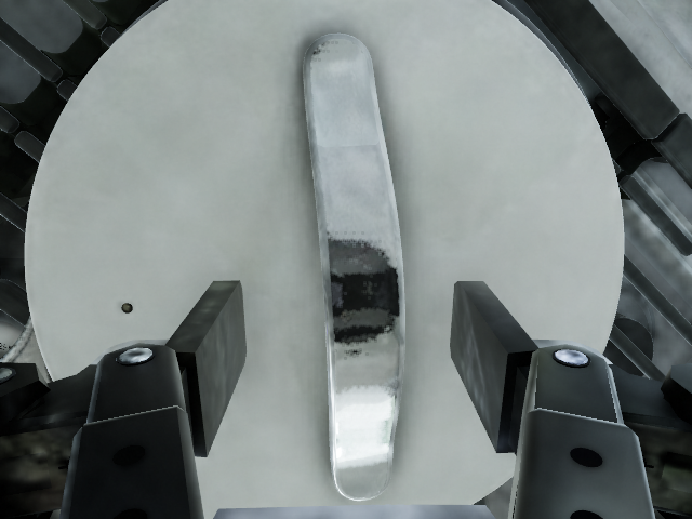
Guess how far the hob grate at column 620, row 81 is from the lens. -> 0.289m.
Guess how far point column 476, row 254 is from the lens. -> 0.171m.
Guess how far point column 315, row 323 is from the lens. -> 0.168m.
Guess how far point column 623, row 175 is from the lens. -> 0.307m.
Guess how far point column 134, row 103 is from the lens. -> 0.150m.
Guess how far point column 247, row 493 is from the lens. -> 0.177m.
